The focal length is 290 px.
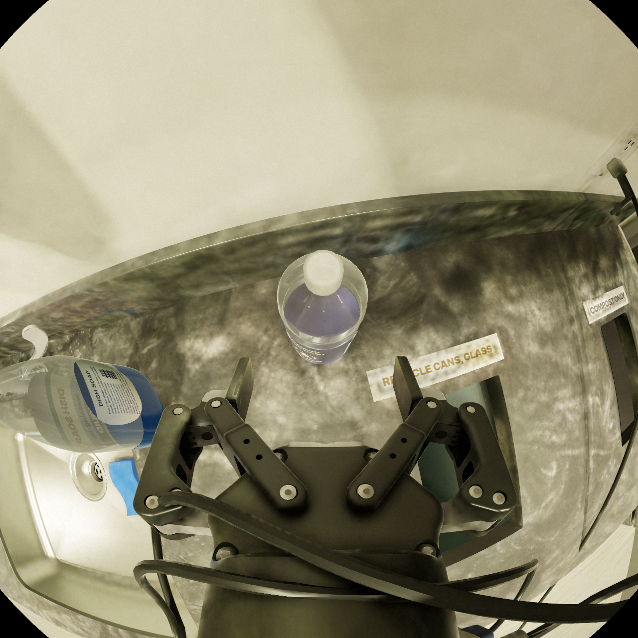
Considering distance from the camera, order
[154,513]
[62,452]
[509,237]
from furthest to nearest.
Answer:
1. [62,452]
2. [509,237]
3. [154,513]

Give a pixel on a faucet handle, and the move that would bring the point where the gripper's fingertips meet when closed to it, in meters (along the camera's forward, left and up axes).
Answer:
(32, 336), offset (0.052, 0.360, 0.003)

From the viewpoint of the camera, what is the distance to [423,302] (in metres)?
0.340

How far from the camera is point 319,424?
0.301 metres

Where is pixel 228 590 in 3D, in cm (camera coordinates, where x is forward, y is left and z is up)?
(4.4, 2.1, -6.4)

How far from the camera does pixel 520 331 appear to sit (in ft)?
1.080

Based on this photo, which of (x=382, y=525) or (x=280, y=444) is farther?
(x=280, y=444)

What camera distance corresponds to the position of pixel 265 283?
34.7cm

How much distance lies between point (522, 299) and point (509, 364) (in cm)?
10.1

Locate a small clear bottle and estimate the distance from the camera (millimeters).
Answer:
[329, 330], 183 millimeters

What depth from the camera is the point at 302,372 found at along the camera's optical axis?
317 millimetres

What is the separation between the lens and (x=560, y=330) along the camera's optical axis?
32.9 cm

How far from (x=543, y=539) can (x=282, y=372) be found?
0.463m

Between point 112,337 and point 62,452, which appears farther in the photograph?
point 62,452

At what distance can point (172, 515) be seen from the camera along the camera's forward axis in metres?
0.075

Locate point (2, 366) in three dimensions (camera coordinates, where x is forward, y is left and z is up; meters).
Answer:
(0.309, 0.618, -0.093)

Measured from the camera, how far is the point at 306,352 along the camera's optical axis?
248mm

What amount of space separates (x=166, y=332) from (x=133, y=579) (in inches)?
21.92

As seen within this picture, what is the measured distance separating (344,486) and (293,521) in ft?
0.074
